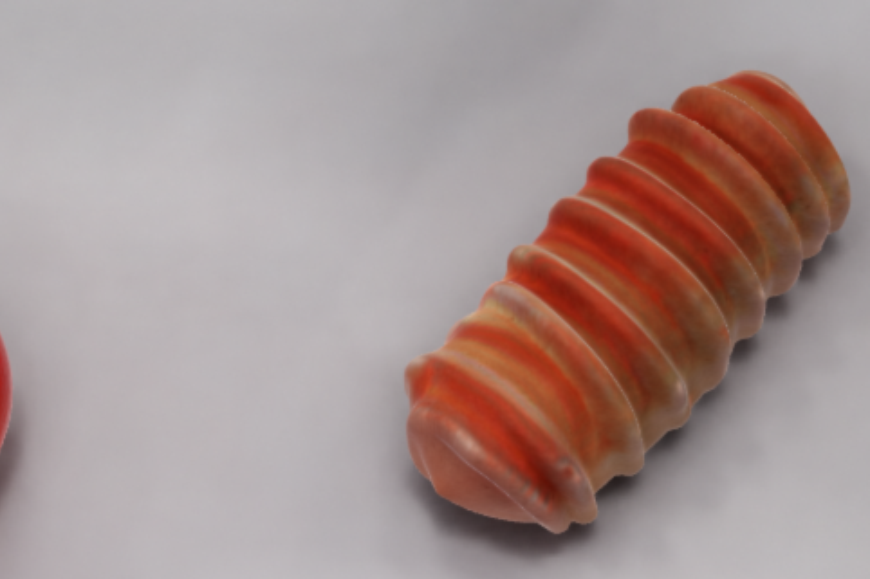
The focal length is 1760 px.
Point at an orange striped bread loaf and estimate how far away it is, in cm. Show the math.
Location: (677, 210)
Opposite edges: (449, 501), (806, 104)
Size in the image = √((806 - 449)² + (501 - 104)²) = 534 px
Physical size ≈ 14.0 cm
Distance = focal length × physical size / size in the image = 1760 × 14.0 / 534 = 46.1 cm
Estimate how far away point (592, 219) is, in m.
0.452
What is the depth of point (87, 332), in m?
0.506
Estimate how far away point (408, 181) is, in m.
0.529
